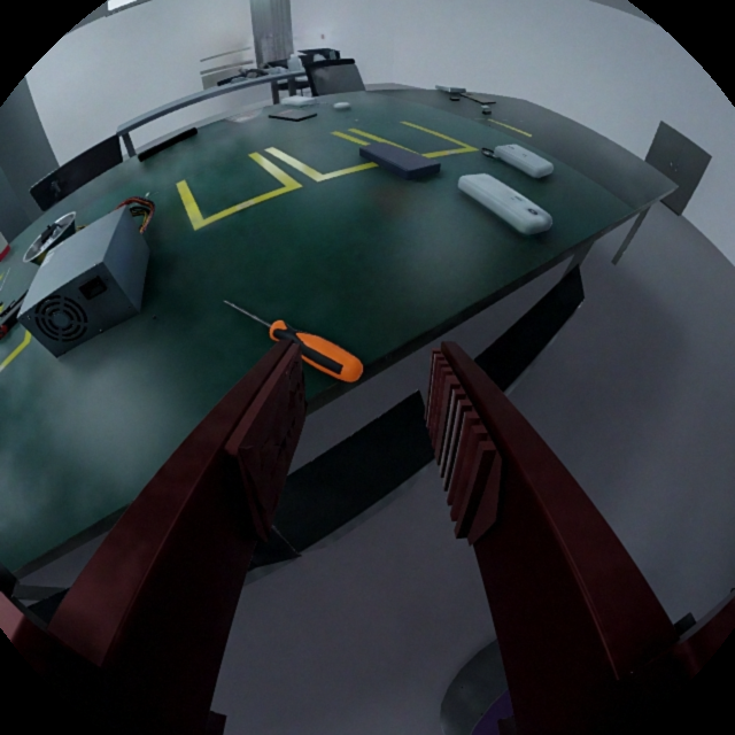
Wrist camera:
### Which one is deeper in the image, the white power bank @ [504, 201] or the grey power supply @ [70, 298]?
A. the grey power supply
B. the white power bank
B

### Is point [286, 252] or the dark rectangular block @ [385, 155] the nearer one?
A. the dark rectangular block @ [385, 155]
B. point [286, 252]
B

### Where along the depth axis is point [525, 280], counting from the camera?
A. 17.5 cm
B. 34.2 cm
B

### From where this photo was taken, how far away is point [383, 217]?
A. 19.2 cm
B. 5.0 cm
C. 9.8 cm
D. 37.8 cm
D

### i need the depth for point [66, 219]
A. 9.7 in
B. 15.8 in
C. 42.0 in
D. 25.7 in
B

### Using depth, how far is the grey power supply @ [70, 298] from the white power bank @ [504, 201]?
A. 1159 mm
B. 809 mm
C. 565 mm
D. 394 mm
C

